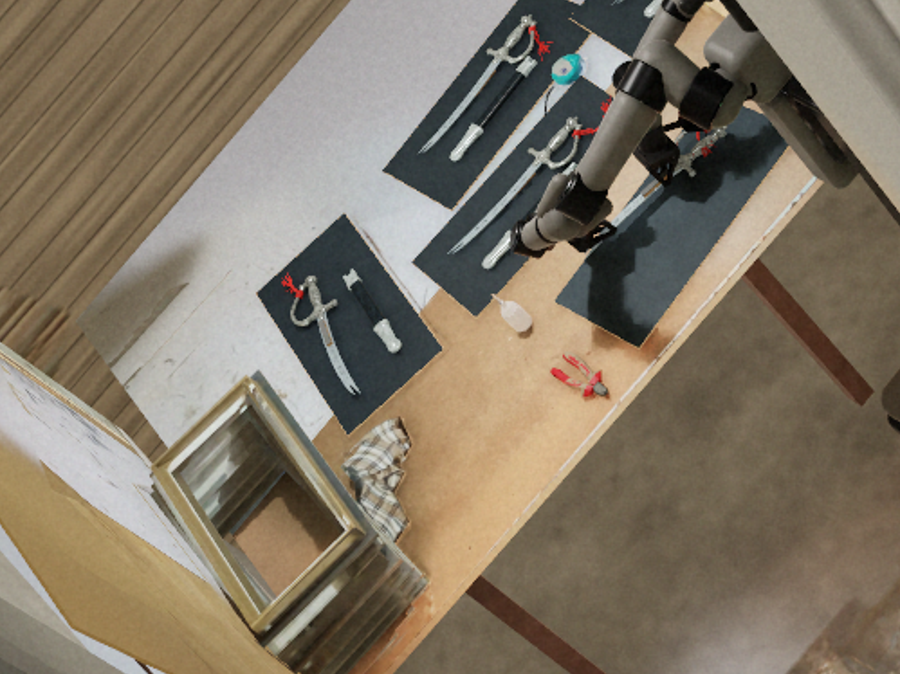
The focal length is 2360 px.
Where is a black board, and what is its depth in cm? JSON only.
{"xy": [448, 141], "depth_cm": 495.3}
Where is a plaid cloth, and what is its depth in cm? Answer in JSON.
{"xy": [388, 440], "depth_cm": 455.4}
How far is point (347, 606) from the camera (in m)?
4.254
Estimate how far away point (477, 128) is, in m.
4.903
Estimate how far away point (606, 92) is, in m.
4.786
